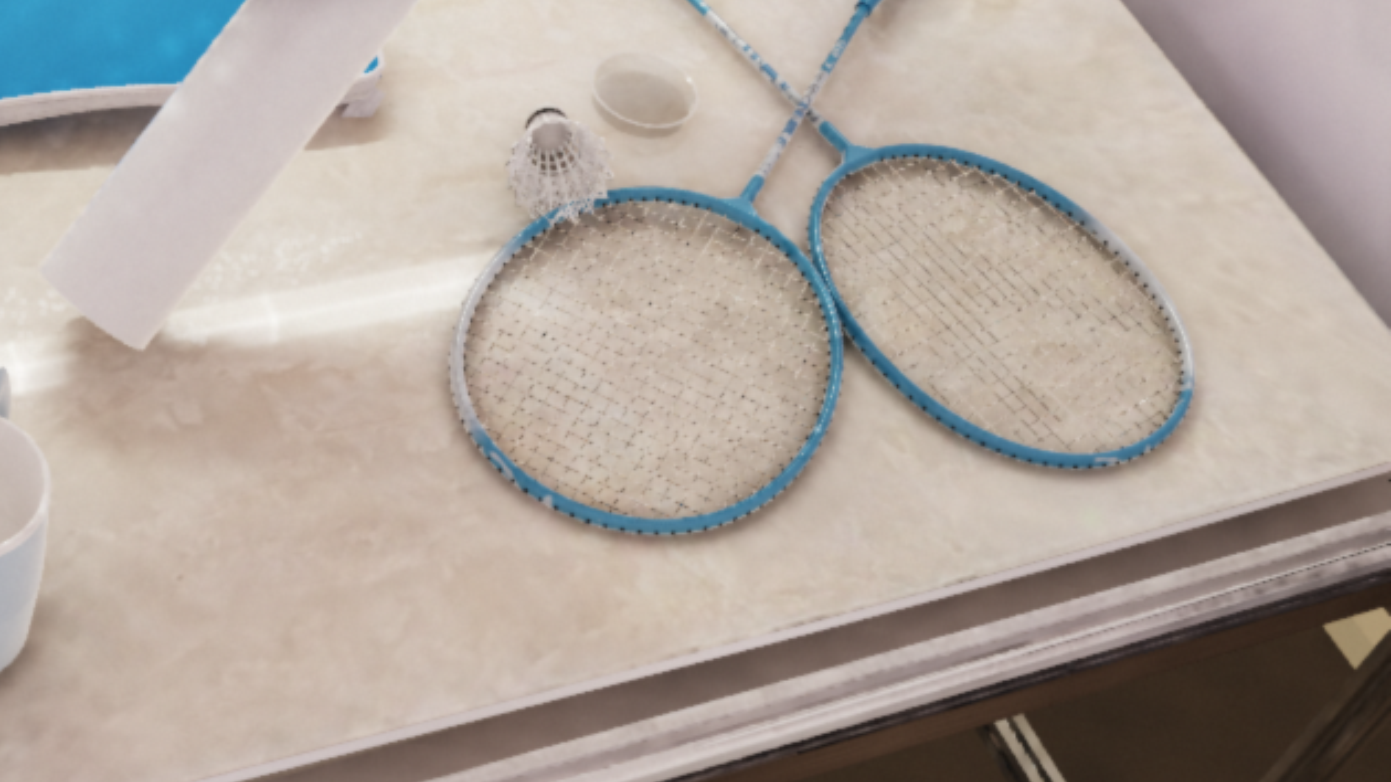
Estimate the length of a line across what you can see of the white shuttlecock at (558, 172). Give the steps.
True size ≈ 5.3 cm
Edges: (541, 213), (580, 123)
Size in pixels = √((580 − 541)² + (213 − 123)²) = 98 px
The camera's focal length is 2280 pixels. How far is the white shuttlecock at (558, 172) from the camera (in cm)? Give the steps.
Distance from the camera = focal length × true size / size in pixels = 2280 × 5.3 / 98 = 123.3 cm
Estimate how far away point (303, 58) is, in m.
1.077
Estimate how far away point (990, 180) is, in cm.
136.4
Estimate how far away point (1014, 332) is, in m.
1.279
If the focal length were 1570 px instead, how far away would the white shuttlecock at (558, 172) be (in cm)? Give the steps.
Distance from the camera = focal length × true size / size in pixels = 1570 × 5.3 / 98 = 84.9 cm
